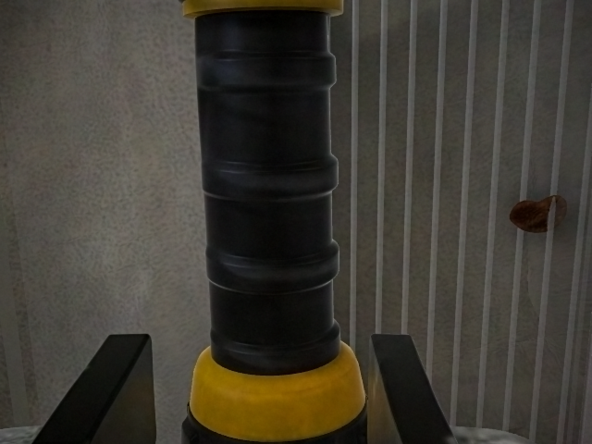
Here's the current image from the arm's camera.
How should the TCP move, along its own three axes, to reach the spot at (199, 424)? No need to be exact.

left 3 cm / down 6 cm / forward 9 cm

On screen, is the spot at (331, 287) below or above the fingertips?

above

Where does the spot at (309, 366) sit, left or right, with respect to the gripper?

right

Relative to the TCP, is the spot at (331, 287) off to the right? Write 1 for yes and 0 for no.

1

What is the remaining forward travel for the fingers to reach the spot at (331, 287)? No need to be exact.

~10 cm

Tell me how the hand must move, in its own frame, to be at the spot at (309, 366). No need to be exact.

right 1 cm / down 4 cm / forward 9 cm

